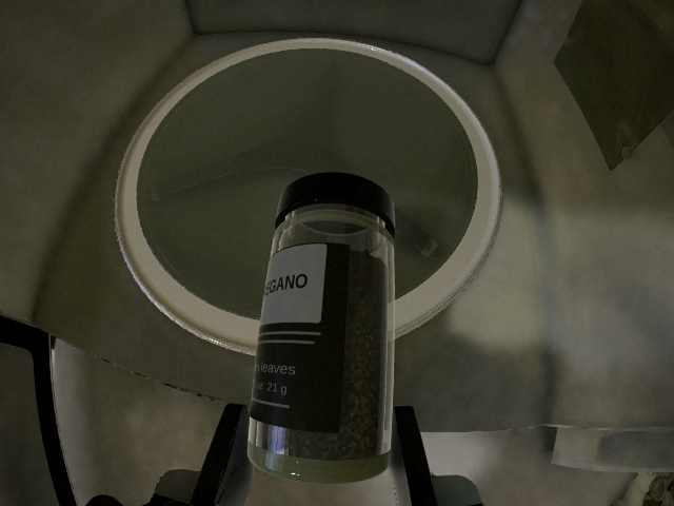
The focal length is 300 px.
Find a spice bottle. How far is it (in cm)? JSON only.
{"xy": [320, 377], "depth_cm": 6.9}
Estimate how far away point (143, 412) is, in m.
0.164
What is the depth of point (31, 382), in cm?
12.0
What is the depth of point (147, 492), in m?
0.139
